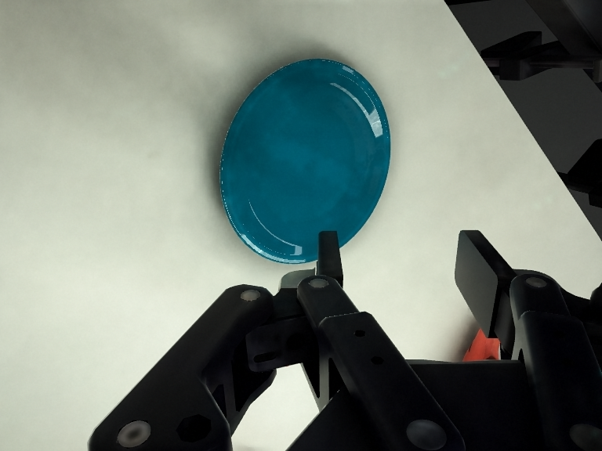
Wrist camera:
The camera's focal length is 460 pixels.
the spot at pixel [513, 312] or the teal plate near [315, 109] farther away - The teal plate near [315, 109].
far object the spot at pixel [306, 2] vs the spot at pixel [51, 76] - The spot at pixel [306, 2].
camera-to-spot at pixel [403, 55] distance - 24 cm.
depth order the spot at pixel [545, 287] vs the spot at pixel [483, 317] - farther - The spot at pixel [483, 317].
measured depth of the spot at pixel [251, 386] - 12 cm.
